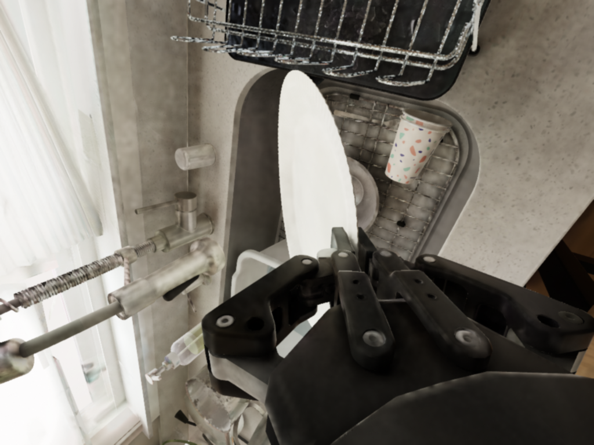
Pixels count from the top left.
From the hand's current position, the paper cup at (420, 120) is to the right.
With respect to the gripper tips, the lateral displacement of the white speckled cup at (401, 169) is 177 millimeters right.
Seen from the wrist camera, the tap lever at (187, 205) is offset from the fingertips by 242 millimeters left.
The lateral offset of the tap spout at (177, 279) from the gripper fingertips is 169 millimeters left.
Judging by the wrist camera, the tool tip reaches alignment with the tap spout at (177, 279) by moving down.
As shown by the wrist cam, the gripper reaches the paper cup at (420, 120) in aim by moving up.
